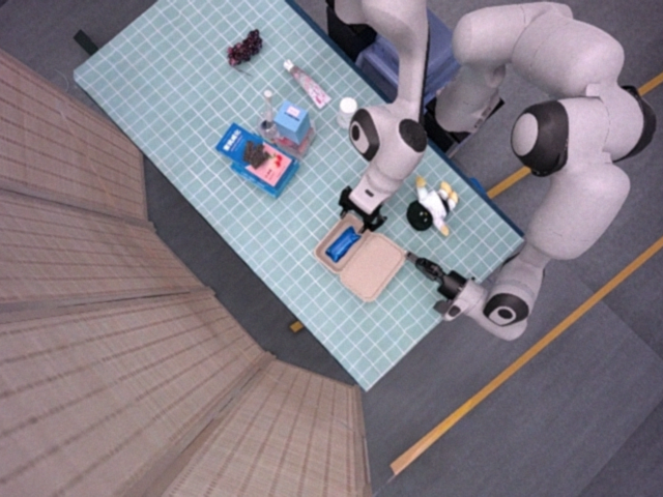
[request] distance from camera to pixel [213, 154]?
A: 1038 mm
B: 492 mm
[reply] A: 1038 mm
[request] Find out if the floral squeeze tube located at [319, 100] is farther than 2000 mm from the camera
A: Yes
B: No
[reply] B: No
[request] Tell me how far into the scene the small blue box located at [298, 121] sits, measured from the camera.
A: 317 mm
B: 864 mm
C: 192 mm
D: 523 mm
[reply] B: 864 mm
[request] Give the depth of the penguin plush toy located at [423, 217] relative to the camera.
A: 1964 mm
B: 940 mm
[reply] B: 940 mm
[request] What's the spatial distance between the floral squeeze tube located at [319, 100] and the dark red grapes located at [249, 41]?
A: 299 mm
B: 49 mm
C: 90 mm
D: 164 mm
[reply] A: 299 mm
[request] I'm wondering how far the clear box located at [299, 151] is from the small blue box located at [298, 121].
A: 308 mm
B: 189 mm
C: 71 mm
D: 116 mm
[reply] D: 116 mm
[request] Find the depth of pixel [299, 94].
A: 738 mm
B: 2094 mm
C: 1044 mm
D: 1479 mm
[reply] C: 1044 mm
